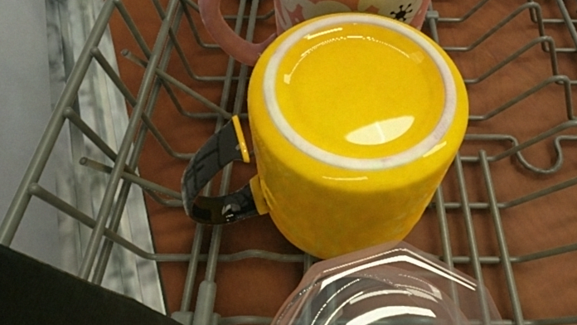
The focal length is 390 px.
With depth held fixed, what translation aligns the gripper with the yellow cup at pixel (365, 135)? Measure in inches.

Left: 0.2 inches; up: 1.3 inches.

With depth held fixed, what translation aligns the gripper with the spot at pixel (518, 118)? Measure in inches.

Right: 4.1 inches; up: 1.1 inches.

With depth held fixed, what translation aligns the gripper with the spot at pixel (544, 37)? Measure in inches.

Right: 4.2 inches; up: 3.0 inches.

What is the lateral distance, with direction, from the gripper tips to the spot at pixel (555, 266)? Measure in inches.

Right: 3.9 inches.

